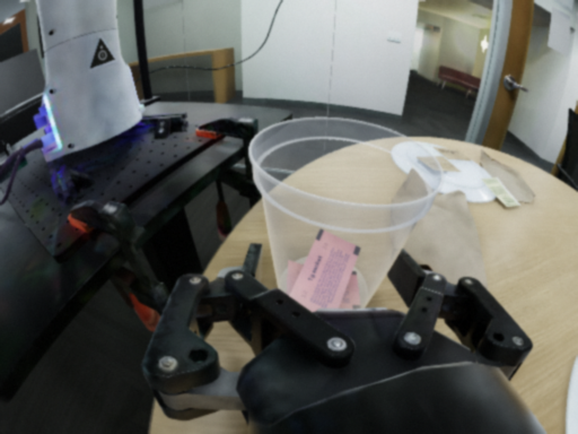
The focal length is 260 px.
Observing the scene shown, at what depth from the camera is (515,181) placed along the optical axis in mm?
340

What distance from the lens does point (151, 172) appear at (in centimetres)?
26.8

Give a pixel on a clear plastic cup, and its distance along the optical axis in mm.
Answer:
[336,181], 172 mm

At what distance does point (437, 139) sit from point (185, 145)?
47.0 centimetres

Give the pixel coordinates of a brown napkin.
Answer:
(526, 193)

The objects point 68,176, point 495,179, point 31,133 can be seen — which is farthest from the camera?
point 31,133

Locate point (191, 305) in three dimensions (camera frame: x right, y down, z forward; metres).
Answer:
(-0.036, 0.033, 0.088)

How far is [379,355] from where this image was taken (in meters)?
0.071

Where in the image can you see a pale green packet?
[498, 189]

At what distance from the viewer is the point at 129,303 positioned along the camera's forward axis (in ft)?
0.901

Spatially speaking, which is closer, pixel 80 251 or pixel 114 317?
pixel 80 251

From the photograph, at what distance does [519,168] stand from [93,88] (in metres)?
0.756

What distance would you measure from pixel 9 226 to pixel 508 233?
0.638 m

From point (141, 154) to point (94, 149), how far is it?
0.124 m

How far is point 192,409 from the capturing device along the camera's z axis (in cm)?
6.3

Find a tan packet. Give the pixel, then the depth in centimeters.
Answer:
(447, 154), 36.6 centimeters

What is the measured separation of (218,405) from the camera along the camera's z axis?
0.063 meters

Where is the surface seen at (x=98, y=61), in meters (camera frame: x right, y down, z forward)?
(-0.230, -0.187, 0.213)

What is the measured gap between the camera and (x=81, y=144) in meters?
0.241

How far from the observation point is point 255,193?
0.371 m
